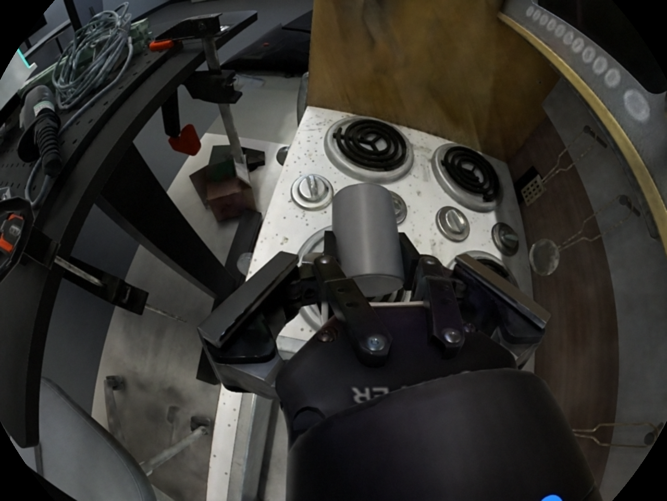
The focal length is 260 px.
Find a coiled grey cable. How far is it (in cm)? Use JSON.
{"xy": [112, 59], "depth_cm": 14.5}
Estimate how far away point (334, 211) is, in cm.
16.2
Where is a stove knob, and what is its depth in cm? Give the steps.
Location: (307, 189)
Edge pixels: (300, 183), (324, 195)
Apparent size = √((324 - 300)² + (195 - 183)²) = 27 px
True size ≈ 3.3 cm
Depth = focal length × true size / apparent size = 260 × 3.3 / 27 = 31.8 cm
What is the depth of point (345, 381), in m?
0.066
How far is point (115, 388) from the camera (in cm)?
55.3
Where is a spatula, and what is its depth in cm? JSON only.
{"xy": [540, 183], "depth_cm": 24.6}
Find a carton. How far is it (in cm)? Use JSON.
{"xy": [232, 196], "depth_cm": 80.0}
